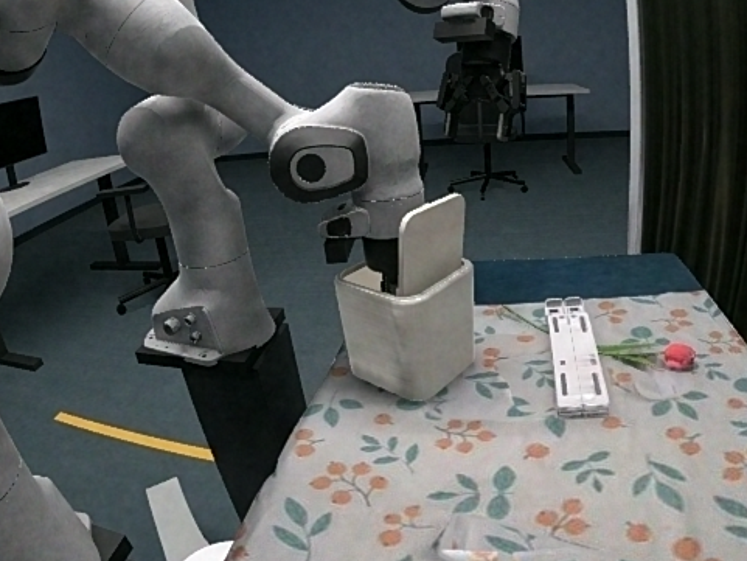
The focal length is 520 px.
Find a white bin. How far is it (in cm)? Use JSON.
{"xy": [435, 303], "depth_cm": 59.6}
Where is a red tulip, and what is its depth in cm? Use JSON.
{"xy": [679, 356], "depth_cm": 59.9}
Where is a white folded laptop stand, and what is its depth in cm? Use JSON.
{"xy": [581, 381], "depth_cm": 59.5}
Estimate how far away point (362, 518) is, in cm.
44.4
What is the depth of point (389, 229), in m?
0.60
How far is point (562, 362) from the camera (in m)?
0.64
